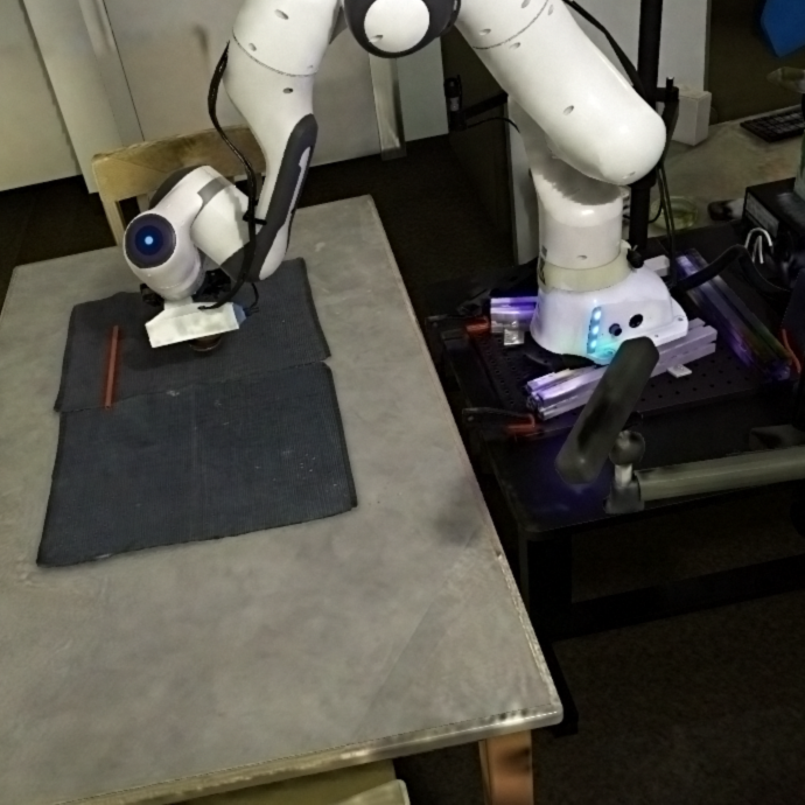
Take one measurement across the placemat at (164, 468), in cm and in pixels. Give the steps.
Real size ~ 43.5 cm
Opposite edges: (50, 489), (345, 436)
Apparent size = sqrt((345 - 50)**2 + (489 - 436)**2) = 300 px
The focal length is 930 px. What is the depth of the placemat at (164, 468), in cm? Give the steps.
Distance = focal length * real size / apparent size = 930 * 43.5 / 300 = 134.8 cm
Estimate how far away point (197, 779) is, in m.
0.959
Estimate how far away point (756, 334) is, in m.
1.337
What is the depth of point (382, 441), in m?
1.319
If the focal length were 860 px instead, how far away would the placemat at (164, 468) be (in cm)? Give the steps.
Distance = focal length * real size / apparent size = 860 * 43.5 / 300 = 124.7 cm
